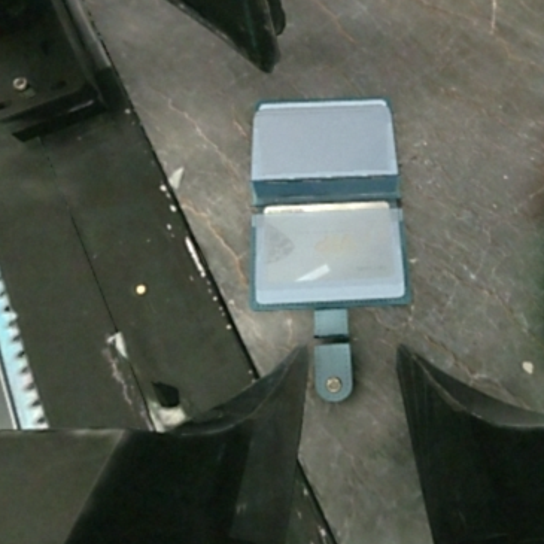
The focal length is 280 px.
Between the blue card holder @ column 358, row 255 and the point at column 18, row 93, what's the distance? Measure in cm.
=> My estimate is 25.0 centimetres.
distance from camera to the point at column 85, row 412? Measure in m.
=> Looks like 0.199 metres.
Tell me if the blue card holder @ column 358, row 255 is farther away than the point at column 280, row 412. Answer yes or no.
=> Yes.
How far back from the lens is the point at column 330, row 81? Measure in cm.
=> The camera is 23.9 centimetres from the point at column 330, row 81.
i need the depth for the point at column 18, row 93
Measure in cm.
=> About 26.2 centimetres from the camera.
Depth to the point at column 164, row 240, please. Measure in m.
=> Around 0.227 metres.
